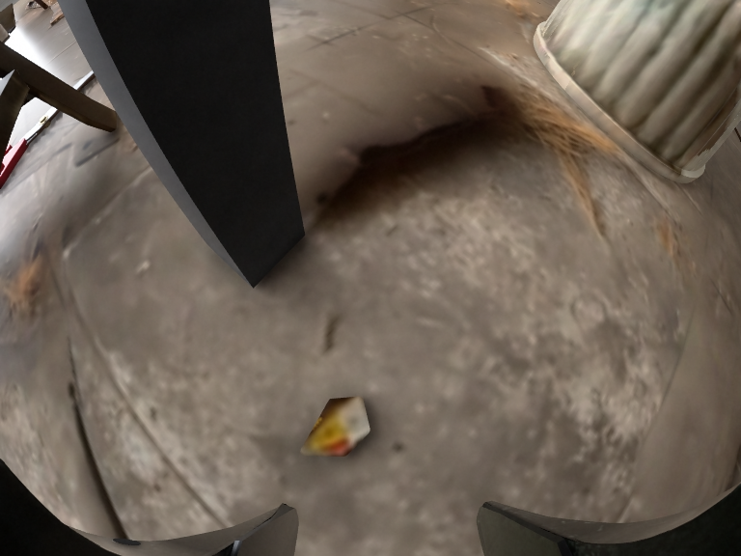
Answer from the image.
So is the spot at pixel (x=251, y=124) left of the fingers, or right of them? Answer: Left, I think.
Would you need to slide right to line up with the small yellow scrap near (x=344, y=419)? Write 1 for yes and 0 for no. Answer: 0
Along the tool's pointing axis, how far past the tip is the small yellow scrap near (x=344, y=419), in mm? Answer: 53 millimetres or so.
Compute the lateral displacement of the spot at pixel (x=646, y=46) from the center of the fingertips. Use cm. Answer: 23.1 centimetres right or so.
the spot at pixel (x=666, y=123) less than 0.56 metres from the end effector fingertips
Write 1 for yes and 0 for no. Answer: 1
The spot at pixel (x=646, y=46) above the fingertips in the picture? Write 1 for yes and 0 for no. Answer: 1.
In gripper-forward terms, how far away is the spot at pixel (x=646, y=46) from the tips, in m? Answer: Around 0.139 metres to go.
